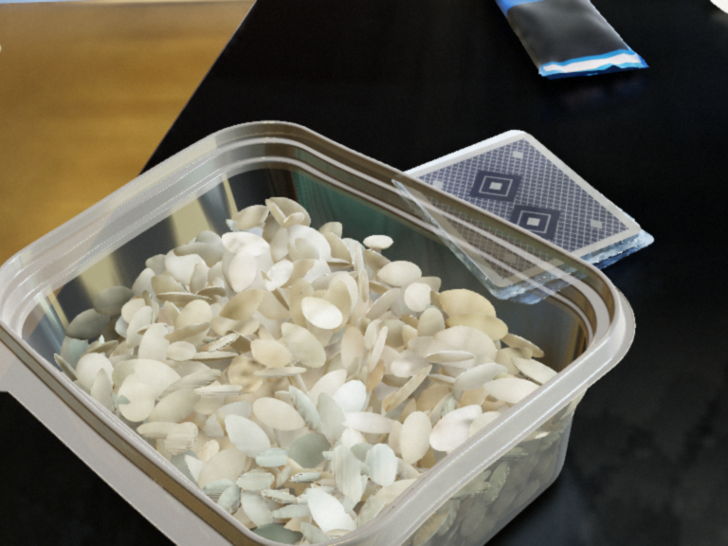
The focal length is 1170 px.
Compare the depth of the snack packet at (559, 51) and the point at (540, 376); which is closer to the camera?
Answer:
point at (540, 376)
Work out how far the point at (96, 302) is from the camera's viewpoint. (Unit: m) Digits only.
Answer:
0.396
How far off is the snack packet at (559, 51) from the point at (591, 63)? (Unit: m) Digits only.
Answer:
0.017
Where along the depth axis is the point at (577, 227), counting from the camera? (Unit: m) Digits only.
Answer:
0.447
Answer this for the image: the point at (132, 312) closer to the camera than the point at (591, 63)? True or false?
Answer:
True.
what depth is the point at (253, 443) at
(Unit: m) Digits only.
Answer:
0.355
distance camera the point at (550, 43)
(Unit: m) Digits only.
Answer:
0.569
